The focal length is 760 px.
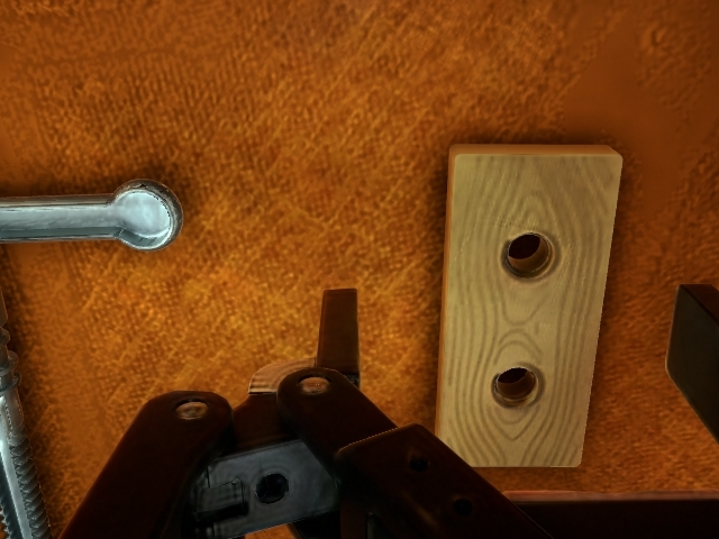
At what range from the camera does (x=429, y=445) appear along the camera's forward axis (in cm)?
9.5

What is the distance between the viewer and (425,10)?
17.2 cm

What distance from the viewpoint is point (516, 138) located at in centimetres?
18.4

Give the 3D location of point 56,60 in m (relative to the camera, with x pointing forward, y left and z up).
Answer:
(0.176, 0.071, 0.049)

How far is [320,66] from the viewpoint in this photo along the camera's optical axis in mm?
177

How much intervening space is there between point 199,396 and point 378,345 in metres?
0.094

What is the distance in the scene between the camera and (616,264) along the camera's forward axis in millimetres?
196

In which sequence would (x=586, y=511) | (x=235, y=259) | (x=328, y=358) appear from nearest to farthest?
(x=586, y=511) < (x=328, y=358) < (x=235, y=259)

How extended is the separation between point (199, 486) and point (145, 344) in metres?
0.099

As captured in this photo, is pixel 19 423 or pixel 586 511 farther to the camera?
pixel 19 423

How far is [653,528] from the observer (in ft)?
0.297

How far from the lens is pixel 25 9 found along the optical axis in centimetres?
17.2

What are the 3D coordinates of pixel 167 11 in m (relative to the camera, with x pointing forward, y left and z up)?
(0.172, 0.044, 0.059)

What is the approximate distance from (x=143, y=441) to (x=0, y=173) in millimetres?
111

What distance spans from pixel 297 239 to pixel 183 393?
81 mm

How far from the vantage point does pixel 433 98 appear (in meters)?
0.180

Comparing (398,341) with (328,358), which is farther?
(398,341)
